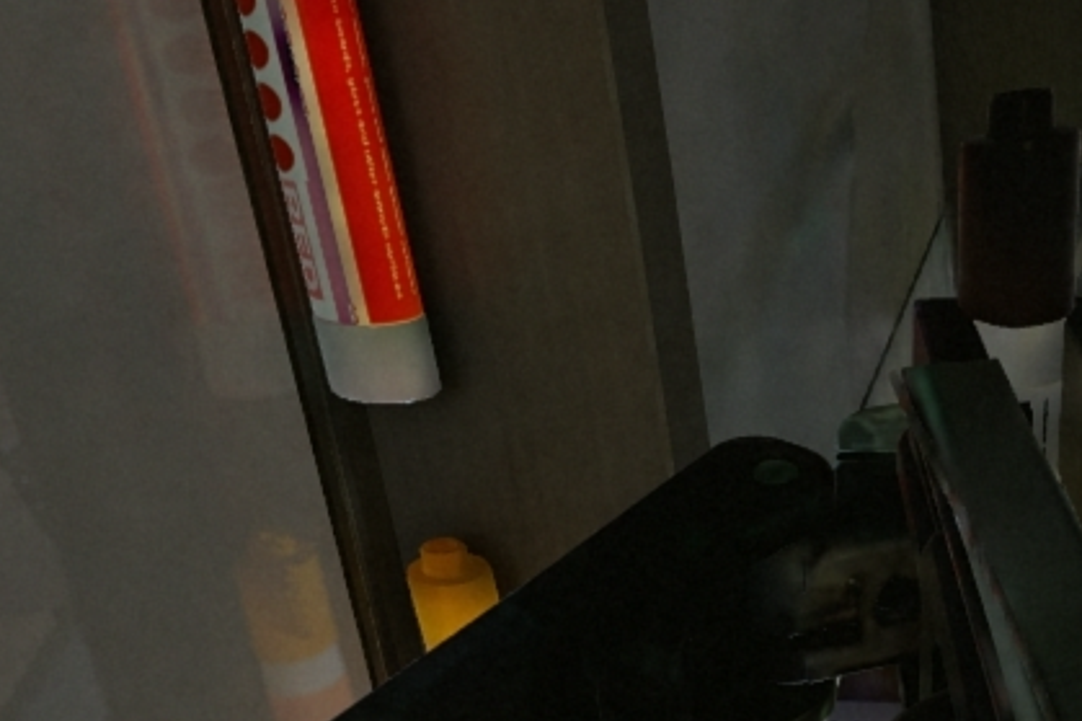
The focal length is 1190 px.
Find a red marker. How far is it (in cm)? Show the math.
Pixel: (367, 342)
Opposite edges: (276, 160), (384, 134)
Size in the image = √((384 - 276)² + (160 - 134)²) = 111 px
Physical size ≈ 2.1 cm
Distance from the camera = focal length · physical size / size in the image = 1190 · 2.1 / 111 = 22.5 cm
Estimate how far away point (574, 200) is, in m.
0.222
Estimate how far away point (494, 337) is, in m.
0.239
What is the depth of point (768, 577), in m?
0.113
